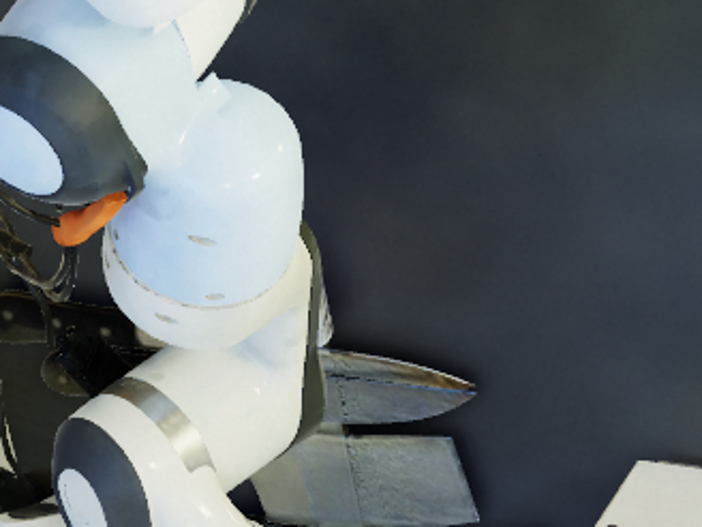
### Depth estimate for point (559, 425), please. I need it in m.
4.31m

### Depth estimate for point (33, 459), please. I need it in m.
4.55m

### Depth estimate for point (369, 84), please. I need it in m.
4.20m

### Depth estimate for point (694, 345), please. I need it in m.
4.21m

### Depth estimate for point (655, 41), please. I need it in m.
4.07m

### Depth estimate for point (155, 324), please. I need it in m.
3.84m

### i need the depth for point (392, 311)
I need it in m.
4.31m

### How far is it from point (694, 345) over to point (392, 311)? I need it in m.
0.22m

